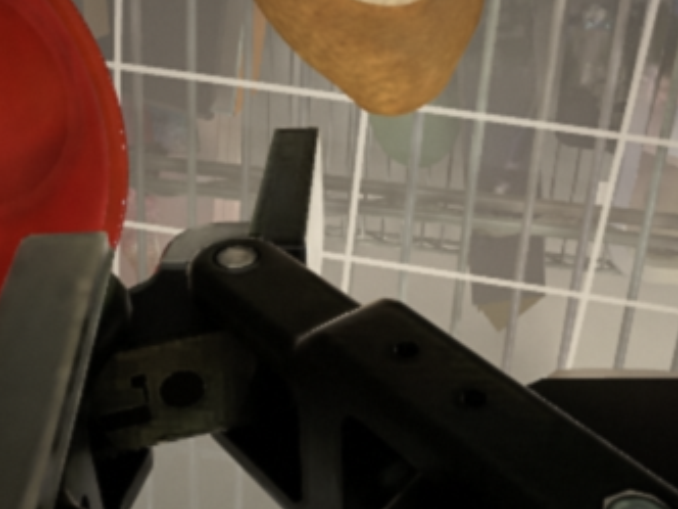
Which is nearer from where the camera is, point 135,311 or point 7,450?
point 7,450

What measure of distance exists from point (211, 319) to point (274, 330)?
14mm

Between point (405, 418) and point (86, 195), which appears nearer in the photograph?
point (405, 418)

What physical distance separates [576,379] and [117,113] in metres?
0.210

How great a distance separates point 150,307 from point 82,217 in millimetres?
227

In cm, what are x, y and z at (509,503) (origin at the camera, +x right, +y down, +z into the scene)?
(1.4, 2.0, 7.7)

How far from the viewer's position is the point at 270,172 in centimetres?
13.9

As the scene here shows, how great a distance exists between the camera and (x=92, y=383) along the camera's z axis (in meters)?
0.101

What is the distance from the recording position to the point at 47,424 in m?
0.085

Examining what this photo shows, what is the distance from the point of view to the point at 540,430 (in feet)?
0.270

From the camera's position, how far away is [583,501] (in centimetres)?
7.5

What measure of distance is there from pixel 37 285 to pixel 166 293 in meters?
0.019

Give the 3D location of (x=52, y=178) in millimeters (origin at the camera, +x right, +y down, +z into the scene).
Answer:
(-103, -27, 349)

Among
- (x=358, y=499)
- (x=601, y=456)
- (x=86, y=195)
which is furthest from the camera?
(x=86, y=195)

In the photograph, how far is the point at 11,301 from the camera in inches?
3.95

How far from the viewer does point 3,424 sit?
8.5cm

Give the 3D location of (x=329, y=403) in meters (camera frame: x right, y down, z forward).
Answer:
(-0.001, 0.015, 0.096)

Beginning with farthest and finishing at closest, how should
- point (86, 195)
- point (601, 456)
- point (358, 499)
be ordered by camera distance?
1. point (86, 195)
2. point (358, 499)
3. point (601, 456)

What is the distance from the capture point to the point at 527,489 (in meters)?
0.077

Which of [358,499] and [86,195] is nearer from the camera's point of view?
[358,499]

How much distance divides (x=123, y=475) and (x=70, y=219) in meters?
0.237

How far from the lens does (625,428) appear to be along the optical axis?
0.092 metres
